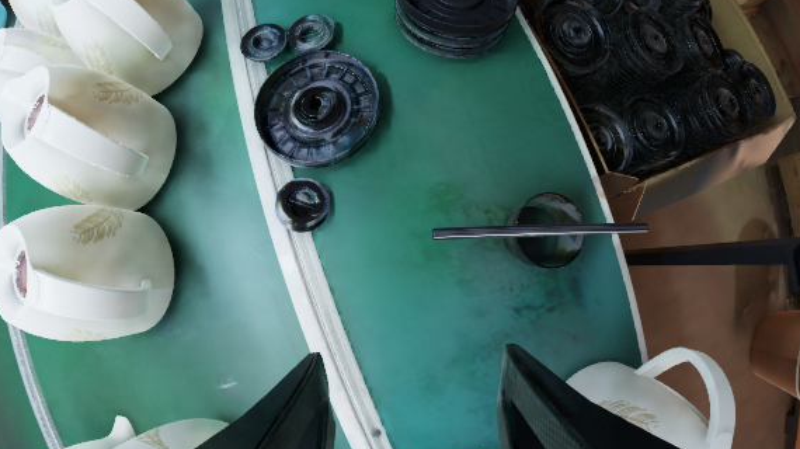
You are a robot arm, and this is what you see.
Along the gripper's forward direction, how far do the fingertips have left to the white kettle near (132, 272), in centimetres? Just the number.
18.9
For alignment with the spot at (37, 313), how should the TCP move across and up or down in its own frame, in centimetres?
left 30.6 / down 5.4
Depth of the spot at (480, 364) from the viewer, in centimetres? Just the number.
38.4
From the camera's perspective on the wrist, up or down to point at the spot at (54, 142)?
up
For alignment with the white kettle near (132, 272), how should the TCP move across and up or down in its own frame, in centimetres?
left 26.9 / down 7.7
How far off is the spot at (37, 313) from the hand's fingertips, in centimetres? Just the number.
32.3
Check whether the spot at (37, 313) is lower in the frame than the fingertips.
No.
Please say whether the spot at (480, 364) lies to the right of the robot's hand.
Yes.
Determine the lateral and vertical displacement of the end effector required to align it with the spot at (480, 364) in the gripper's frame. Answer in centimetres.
right 8.0 / down 21.2
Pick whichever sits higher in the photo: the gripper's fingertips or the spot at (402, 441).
The gripper's fingertips.
